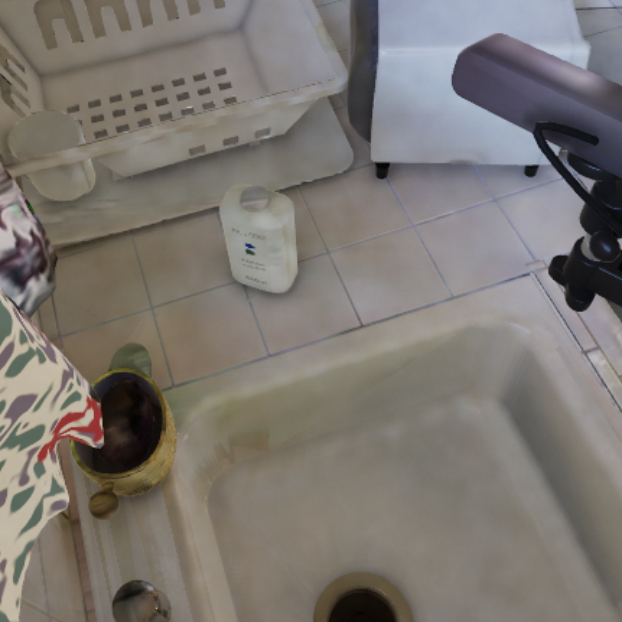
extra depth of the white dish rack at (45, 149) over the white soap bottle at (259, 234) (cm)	15
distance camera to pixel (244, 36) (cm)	107
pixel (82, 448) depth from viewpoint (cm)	74
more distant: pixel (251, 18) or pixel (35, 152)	pixel (251, 18)
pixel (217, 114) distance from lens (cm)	85
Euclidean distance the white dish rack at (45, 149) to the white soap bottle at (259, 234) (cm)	35
